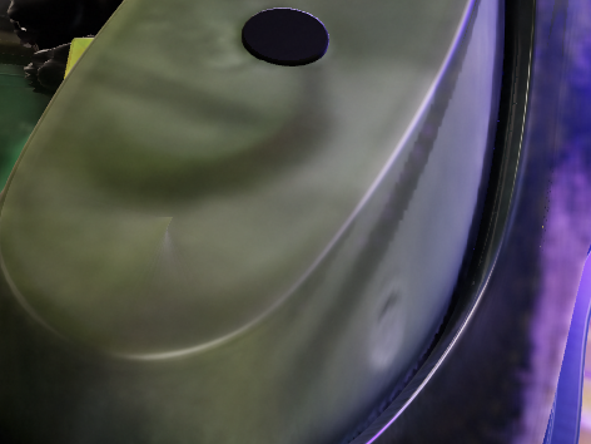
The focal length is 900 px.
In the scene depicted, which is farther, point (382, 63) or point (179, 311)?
point (382, 63)

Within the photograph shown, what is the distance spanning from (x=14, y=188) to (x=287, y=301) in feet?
0.08

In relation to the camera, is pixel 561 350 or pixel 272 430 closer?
pixel 272 430

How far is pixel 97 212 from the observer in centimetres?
7.5

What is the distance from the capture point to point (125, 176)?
7.9 cm

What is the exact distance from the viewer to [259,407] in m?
0.07

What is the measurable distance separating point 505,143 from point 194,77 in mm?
48

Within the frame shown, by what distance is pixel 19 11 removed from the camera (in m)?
1.45

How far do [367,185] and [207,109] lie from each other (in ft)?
0.06

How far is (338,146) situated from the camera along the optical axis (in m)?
0.09

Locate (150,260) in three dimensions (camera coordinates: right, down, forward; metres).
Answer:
(-0.011, 0.003, 0.071)

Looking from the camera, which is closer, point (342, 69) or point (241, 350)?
point (241, 350)

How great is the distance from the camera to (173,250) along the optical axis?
0.07 meters

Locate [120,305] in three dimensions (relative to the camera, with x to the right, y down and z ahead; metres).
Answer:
(-0.013, 0.006, 0.068)

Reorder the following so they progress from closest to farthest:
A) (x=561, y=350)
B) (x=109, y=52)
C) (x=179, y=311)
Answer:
(x=179, y=311), (x=109, y=52), (x=561, y=350)

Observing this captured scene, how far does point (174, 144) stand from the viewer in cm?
8.2

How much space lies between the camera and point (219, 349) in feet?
0.22

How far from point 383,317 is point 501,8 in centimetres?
5.3

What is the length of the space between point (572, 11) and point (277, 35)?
0.214 feet

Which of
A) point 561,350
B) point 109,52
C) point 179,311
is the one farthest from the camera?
point 561,350

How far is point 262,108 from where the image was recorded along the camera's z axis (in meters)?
0.09

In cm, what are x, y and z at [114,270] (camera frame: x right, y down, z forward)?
(-1.4, 0.4, 7.0)

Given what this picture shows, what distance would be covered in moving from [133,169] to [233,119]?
0.038 ft
